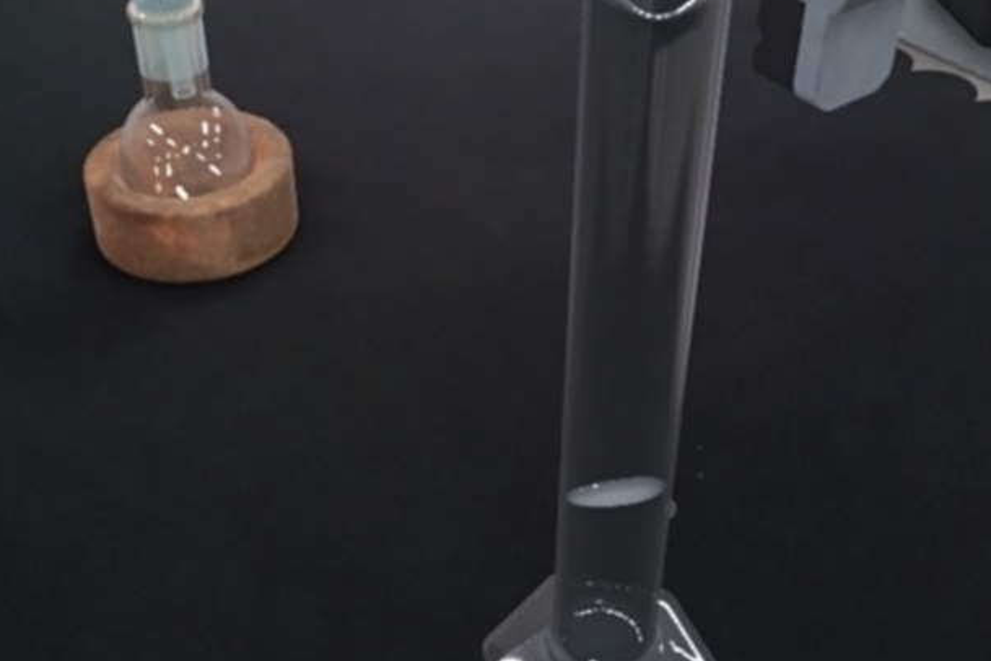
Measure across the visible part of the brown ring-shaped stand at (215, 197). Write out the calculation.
True size ≈ 7.5 cm
Edges: (91, 211), (294, 189)
Size in pixels = √((294 - 91)² + (211 - 189)²) = 204 px
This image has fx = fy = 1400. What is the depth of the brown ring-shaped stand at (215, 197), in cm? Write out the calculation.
Distance from the camera = focal length · true size / size in pixels = 1400 · 7.5 / 204 = 51.5 cm
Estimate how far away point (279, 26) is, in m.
0.685
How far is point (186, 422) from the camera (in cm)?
45.9
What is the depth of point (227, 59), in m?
0.660
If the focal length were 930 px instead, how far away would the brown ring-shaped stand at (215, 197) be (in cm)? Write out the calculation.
Distance from the camera = focal length · true size / size in pixels = 930 · 7.5 / 204 = 34.2 cm
